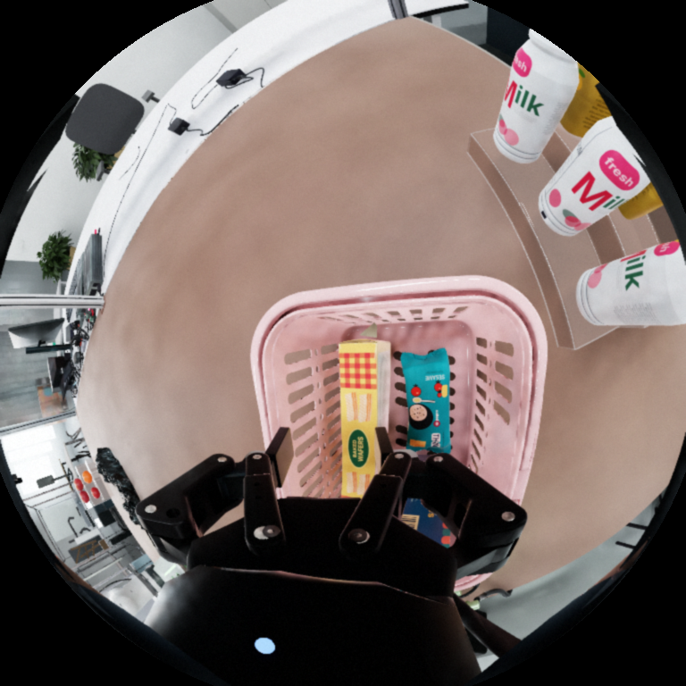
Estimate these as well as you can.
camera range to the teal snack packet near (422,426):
25.6 centimeters
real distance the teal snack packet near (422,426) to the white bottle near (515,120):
33.8 centimeters
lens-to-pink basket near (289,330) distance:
18.9 centimeters
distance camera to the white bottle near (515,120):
13.2 centimeters
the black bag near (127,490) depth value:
59.6 centimeters
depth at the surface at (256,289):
35.7 centimeters
